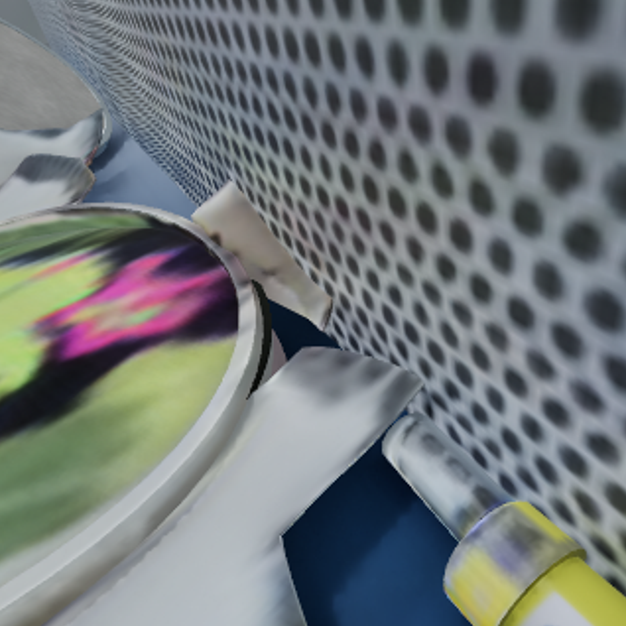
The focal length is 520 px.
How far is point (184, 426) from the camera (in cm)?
15.0
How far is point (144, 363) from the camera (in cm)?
17.0
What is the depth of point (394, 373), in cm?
15.6
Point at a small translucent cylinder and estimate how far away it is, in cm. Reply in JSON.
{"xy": [445, 463], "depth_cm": 13.9}
